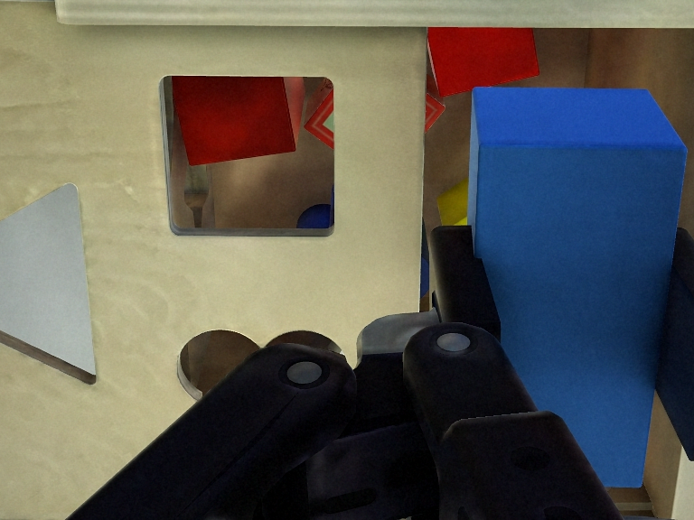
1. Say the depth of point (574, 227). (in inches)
~5.8 inches
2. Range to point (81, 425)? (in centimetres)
~23.6 centimetres
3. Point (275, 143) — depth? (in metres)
~0.267 metres
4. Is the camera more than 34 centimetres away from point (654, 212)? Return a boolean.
false
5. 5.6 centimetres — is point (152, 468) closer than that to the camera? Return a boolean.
false
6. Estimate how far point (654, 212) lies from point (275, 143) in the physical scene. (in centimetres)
~14.0 centimetres
